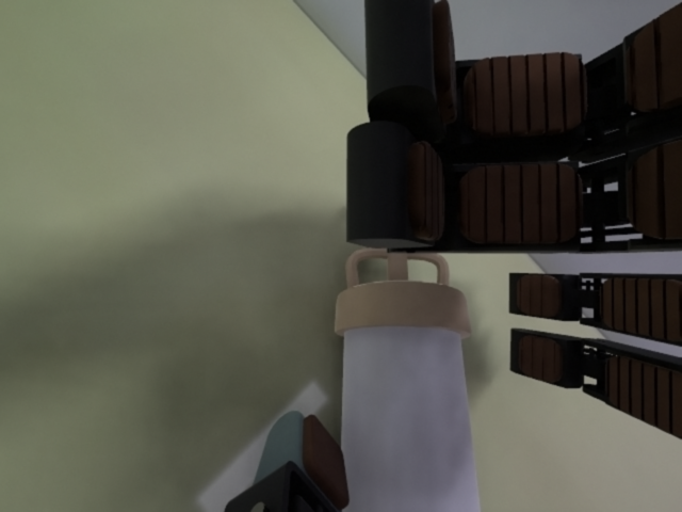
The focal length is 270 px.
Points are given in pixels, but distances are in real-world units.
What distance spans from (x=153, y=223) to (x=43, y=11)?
5.70 inches

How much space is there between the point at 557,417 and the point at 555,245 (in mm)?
158

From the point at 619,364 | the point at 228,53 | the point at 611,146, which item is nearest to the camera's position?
the point at 611,146

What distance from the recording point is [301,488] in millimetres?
65

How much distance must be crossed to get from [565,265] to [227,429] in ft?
0.784

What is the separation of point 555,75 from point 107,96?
0.634 feet

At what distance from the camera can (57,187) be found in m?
0.117

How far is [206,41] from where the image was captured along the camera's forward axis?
0.605 feet

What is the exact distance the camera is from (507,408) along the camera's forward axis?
150mm

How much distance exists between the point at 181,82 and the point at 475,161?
17.7 centimetres

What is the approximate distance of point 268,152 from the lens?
0.164 meters

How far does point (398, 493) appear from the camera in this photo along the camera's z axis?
76 millimetres

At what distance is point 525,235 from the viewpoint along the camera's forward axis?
60 mm

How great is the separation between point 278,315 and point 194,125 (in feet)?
0.386

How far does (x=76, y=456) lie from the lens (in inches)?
3.45

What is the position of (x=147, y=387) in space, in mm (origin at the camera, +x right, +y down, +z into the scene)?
(-71, 49, 101)

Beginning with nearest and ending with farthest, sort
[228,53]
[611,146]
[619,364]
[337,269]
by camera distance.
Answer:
[611,146]
[619,364]
[337,269]
[228,53]

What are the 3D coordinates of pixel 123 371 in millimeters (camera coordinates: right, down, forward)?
(-80, 42, 100)

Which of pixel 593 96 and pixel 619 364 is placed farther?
pixel 619 364

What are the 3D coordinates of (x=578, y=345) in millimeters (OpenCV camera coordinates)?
(98, 37, 113)

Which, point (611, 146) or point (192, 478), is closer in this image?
point (611, 146)

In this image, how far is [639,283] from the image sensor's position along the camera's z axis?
87 millimetres
